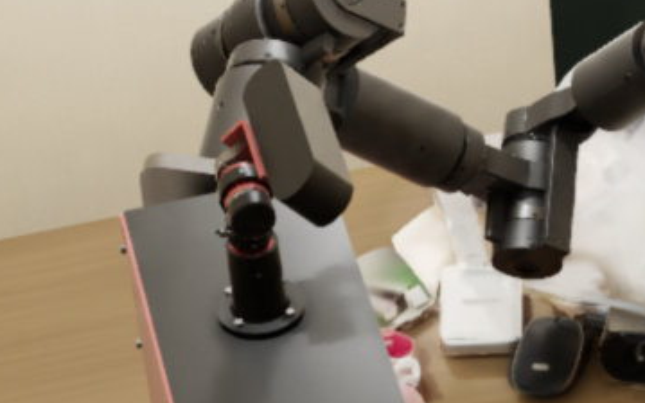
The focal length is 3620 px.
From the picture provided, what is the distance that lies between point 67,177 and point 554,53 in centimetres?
53.8

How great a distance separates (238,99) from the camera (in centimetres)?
299.9

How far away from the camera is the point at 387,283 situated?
11.693ft

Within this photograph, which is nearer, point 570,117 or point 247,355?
point 247,355

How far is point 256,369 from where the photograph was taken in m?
2.68

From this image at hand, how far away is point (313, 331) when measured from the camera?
270.8 cm

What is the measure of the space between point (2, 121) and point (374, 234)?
41.0 cm

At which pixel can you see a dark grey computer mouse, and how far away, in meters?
(534,353), 3.447 meters

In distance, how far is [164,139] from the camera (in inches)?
149.39

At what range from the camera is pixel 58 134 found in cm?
376.4

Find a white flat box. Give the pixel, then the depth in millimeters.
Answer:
(477, 292), 3531 millimeters

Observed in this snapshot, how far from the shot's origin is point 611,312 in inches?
135.05

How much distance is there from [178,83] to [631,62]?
72.0 centimetres

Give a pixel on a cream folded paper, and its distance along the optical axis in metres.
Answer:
(432,236), 3.604 metres

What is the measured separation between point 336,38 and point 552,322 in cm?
56.1

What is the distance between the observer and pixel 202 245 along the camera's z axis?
2.80 meters

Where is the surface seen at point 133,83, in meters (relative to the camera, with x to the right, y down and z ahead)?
(-0.195, -0.122, 3.745)

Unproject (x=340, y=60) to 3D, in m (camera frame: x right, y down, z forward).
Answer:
(0.015, -0.121, 3.112)

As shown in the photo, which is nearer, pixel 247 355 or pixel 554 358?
pixel 247 355
